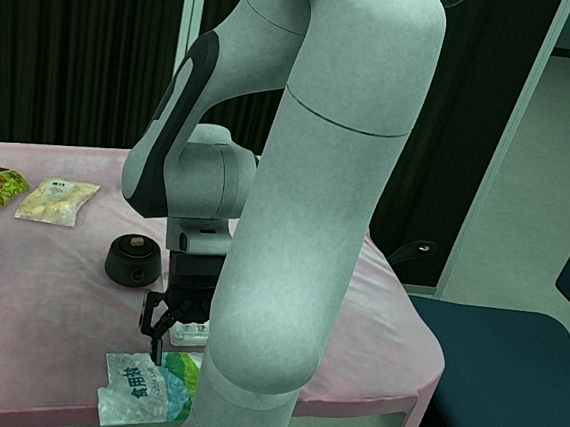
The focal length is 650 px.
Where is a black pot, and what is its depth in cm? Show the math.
Pixel: (139, 272)
Edge pixels: (105, 261), (161, 261)
Span in the image = 161 − 105 = 56 px
Physical span ≈ 9.3 cm
Depth = focal length × physical span / span in the image = 650 × 9.3 / 56 = 107.9 cm
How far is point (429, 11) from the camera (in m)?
0.468
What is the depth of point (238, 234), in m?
0.570
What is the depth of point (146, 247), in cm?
109.5
